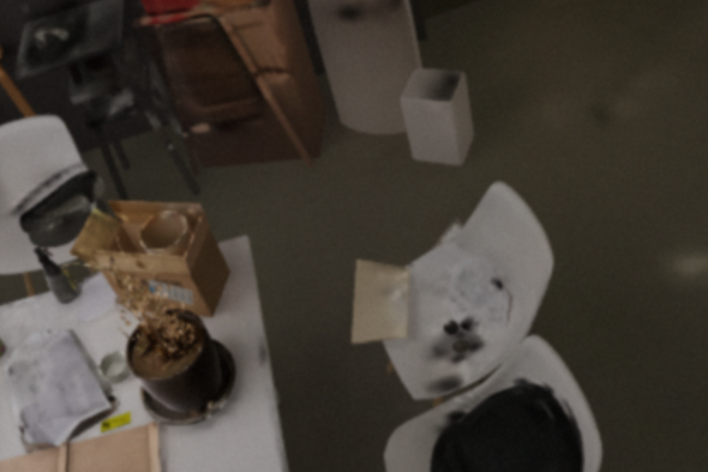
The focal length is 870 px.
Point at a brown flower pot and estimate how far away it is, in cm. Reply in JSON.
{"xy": [170, 373], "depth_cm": 222.3}
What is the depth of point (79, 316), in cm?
269.7
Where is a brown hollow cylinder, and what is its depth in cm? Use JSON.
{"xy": [174, 236], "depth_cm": 254.1}
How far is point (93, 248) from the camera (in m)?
2.55
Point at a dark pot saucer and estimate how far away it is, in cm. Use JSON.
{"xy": [223, 357], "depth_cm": 242.6}
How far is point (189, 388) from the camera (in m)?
2.24
